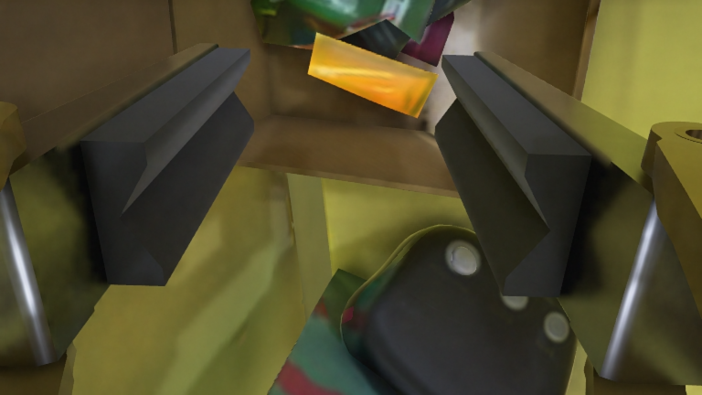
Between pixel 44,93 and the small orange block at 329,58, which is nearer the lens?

Of the small orange block at 329,58 and pixel 44,93, the shallower in depth is pixel 44,93.

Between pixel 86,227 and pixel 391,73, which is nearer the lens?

Of pixel 391,73 and pixel 86,227, the shallower in depth is pixel 86,227.

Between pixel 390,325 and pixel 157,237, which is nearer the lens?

Of pixel 157,237 and pixel 390,325, the shallower in depth is pixel 157,237.

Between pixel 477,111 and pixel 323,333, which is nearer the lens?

Of pixel 323,333 and pixel 477,111, the shallower in depth is pixel 477,111.

